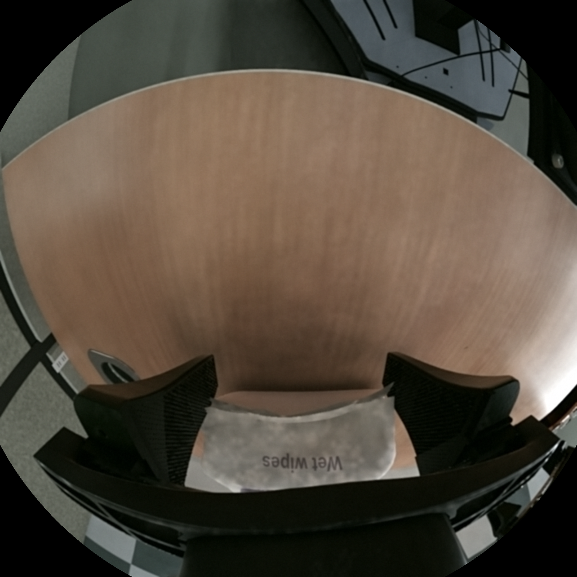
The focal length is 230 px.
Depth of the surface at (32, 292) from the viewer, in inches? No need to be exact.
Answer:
roughly 5 inches
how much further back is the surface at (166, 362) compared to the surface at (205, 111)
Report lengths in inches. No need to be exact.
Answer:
roughly 3 inches
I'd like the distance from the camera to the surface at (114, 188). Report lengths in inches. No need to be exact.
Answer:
roughly 3 inches
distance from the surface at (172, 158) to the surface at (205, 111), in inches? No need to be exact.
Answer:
roughly 1 inch
